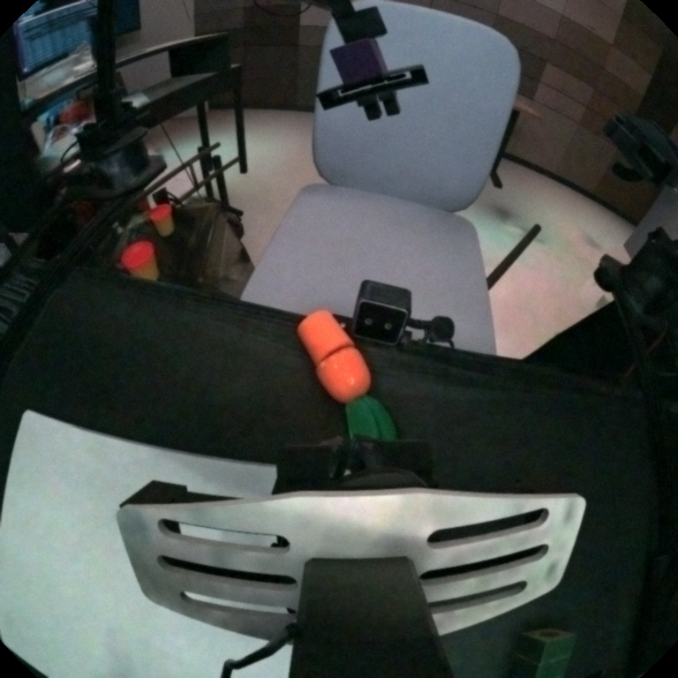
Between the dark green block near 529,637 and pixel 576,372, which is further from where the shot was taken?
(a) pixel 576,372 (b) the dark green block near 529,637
a
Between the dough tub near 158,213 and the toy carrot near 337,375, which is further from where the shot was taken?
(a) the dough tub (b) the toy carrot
a
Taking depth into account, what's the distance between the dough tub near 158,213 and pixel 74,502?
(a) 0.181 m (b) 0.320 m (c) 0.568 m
c
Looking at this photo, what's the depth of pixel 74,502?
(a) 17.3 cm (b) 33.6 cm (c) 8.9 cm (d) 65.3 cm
a
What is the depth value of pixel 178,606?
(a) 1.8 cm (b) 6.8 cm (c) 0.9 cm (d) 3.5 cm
b
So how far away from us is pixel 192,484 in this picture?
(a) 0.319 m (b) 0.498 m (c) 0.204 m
c
